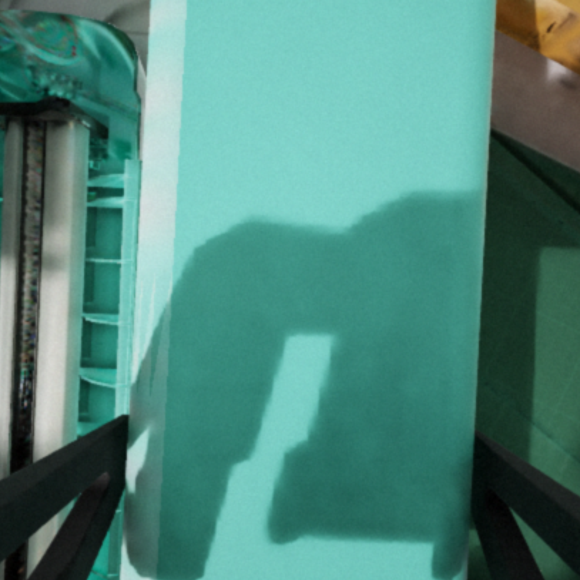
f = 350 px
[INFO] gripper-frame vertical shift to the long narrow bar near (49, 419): down: 5 cm
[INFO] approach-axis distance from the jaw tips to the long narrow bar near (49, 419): 6 cm
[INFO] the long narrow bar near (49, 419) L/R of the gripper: left
